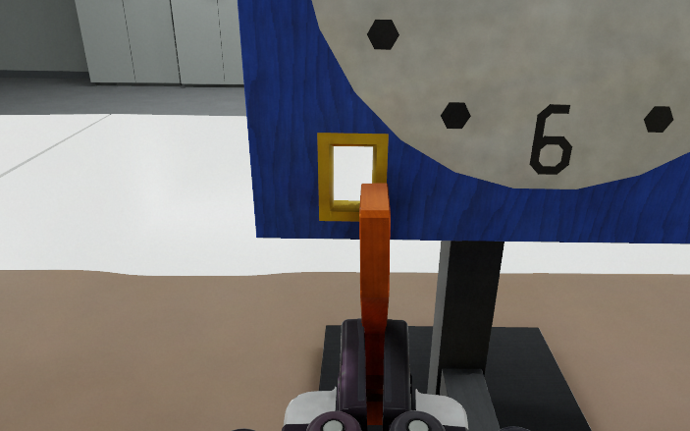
the spot at pixel 479,109 z distance from camera	12.8 cm
the spot at pixel 165,381 distance from lens	32.6 cm
the spot at pixel 248,119 vs the spot at pixel 82,405 closest	The spot at pixel 248,119
the spot at pixel 205,214 z distance from camera	56.1 cm
distance the spot at pixel 248,119 to the spot at pixel 173,299	31.1 cm
the spot at pixel 173,299 distance from lens	40.7 cm
viewer distance to the spot at pixel 157,404	30.9 cm
true distance the spot at pixel 82,405 to the spot at pixel 157,404	4.4 cm
